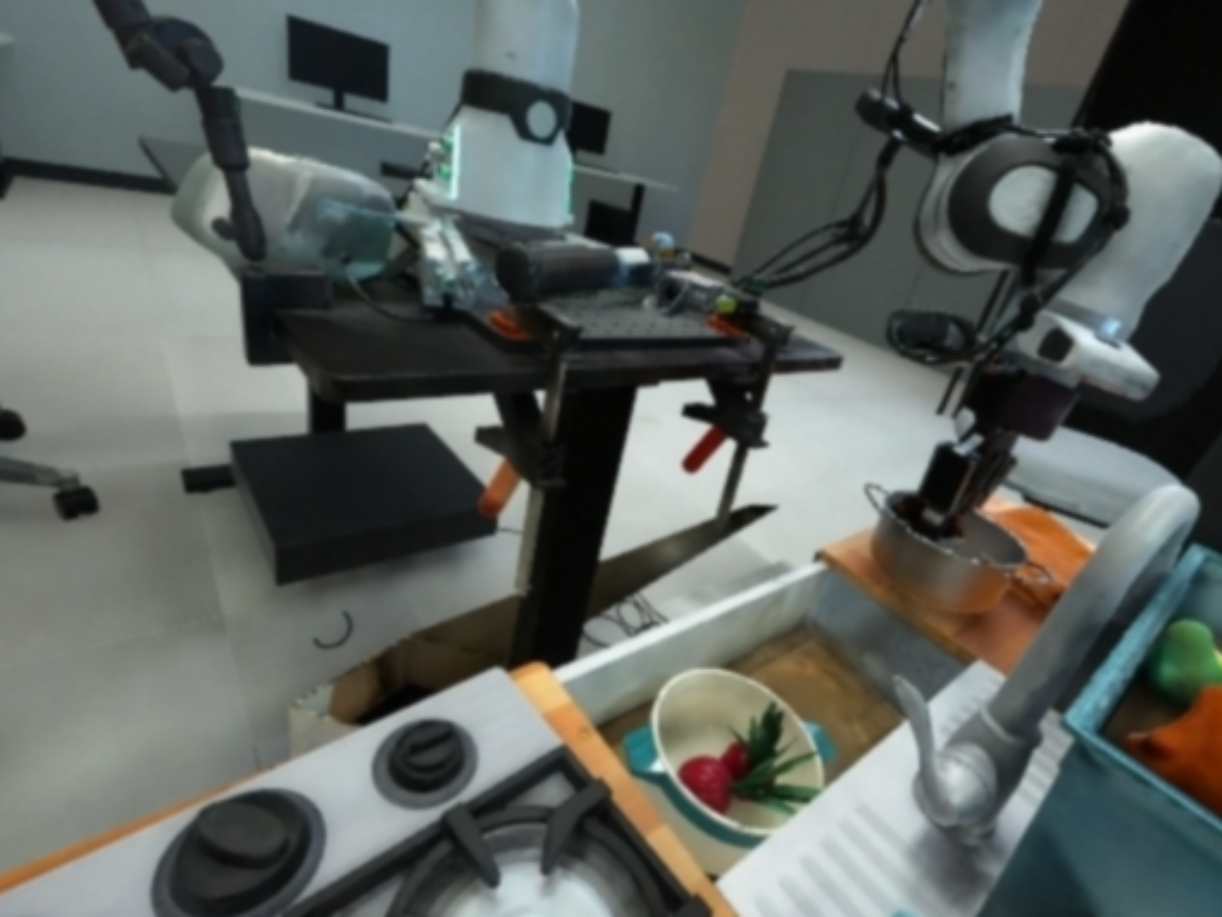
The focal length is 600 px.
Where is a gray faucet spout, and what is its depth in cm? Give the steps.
Pixel: (1130, 556)
Edge pixels: (1005, 730), (1187, 488)
Span in pixels = √((1187 − 1005)² + (730 − 488)²) = 303 px
Physical span ≈ 15.2 cm
Distance from the camera = focal length × physical span / span in pixels = 600 × 15.2 / 303 = 30.1 cm
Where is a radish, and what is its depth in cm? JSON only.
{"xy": [720, 799], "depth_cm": 39.7}
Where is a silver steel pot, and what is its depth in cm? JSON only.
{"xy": [939, 589], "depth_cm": 53.2}
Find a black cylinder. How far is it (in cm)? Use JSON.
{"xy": [551, 277], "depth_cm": 57.1}
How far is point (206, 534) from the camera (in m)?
1.26
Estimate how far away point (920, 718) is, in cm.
31.7
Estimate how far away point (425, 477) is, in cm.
136.1
